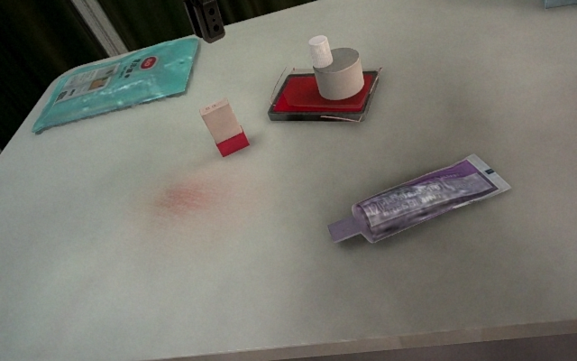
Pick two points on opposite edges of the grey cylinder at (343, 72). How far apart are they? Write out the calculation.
Real size: about 5.1 cm
Opposite edges: (316, 78), (361, 69)
Apparent size = sqrt((361 - 316)^2 + (78 - 69)^2) = 46 px
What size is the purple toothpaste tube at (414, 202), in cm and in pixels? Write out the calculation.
Real size: about 16.1 cm
Opposite edges: (331, 237), (493, 170)
Apparent size = sqrt((493 - 331)^2 + (237 - 170)^2) = 175 px
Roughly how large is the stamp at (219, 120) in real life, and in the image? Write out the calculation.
Real size: about 6.6 cm
Opposite edges: (211, 103), (236, 151)
Apparent size = sqrt((236 - 211)^2 + (151 - 103)^2) = 54 px
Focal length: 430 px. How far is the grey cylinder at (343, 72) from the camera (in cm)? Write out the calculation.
Depth = focal length * real size / apparent size = 430 * 5.1 / 46 = 47.7 cm
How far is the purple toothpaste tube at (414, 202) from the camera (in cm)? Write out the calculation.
Depth = focal length * real size / apparent size = 430 * 16.1 / 175 = 39.6 cm
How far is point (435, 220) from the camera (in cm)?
37.2
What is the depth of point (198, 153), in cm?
53.4
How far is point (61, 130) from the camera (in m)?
0.678
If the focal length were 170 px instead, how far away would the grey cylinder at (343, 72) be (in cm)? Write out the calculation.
Depth = focal length * real size / apparent size = 170 * 5.1 / 46 = 18.8 cm
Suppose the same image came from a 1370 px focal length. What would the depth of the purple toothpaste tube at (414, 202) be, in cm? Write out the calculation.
Depth = focal length * real size / apparent size = 1370 * 16.1 / 175 = 126.0 cm
